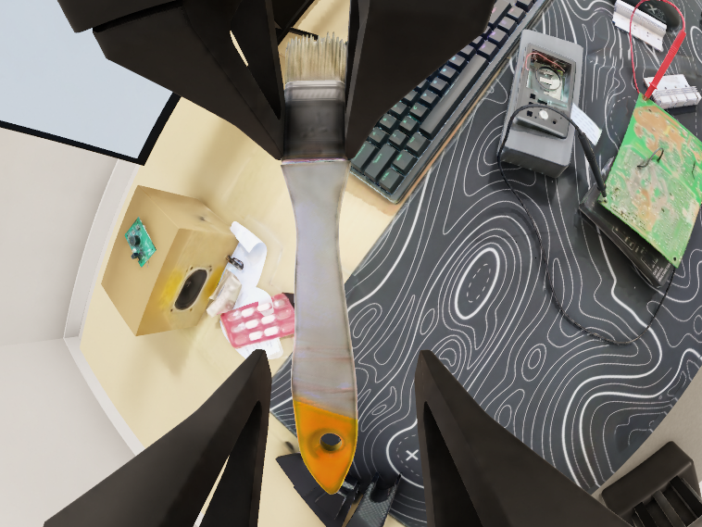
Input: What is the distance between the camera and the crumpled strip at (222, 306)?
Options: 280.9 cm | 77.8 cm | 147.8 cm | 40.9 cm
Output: 40.9 cm
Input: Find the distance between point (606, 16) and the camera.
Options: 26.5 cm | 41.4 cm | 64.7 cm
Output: 26.5 cm
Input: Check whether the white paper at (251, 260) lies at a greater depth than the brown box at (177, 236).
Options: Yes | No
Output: Yes
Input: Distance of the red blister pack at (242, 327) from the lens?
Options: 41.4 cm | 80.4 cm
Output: 41.4 cm
